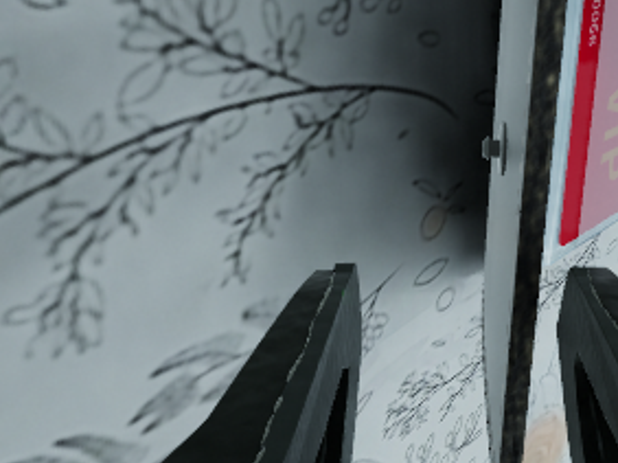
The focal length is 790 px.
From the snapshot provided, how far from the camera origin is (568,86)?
0.168 metres

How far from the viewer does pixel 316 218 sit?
14.8 cm

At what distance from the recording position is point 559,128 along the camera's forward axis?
0.172 m

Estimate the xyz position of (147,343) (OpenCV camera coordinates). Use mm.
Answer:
(-24, 17, 131)

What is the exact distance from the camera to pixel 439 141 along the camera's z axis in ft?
0.544

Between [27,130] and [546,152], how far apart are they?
6.6 cm

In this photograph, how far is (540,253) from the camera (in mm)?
105

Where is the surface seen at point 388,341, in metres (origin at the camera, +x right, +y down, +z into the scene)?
(0.018, 0.024, 0.176)

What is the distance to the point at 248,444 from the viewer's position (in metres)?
0.070

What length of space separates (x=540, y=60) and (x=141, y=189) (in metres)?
0.061

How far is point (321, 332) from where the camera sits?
0.283ft

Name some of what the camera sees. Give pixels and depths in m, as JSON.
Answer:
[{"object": "red card", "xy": [579, 148], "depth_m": 0.178}]

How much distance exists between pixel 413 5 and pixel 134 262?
6.9 centimetres

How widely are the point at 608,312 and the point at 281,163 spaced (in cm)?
6.8

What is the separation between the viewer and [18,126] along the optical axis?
0.346 ft
